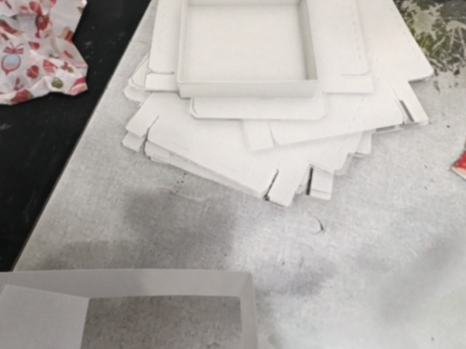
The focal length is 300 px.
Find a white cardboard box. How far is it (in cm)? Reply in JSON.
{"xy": [247, 20], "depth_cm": 26.0}
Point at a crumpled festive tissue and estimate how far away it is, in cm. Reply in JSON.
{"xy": [28, 58], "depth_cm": 27.8}
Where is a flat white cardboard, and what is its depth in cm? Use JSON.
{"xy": [226, 144], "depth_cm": 22.2}
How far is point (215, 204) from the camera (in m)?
0.21
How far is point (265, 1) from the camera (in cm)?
26.3
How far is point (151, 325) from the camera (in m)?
0.18
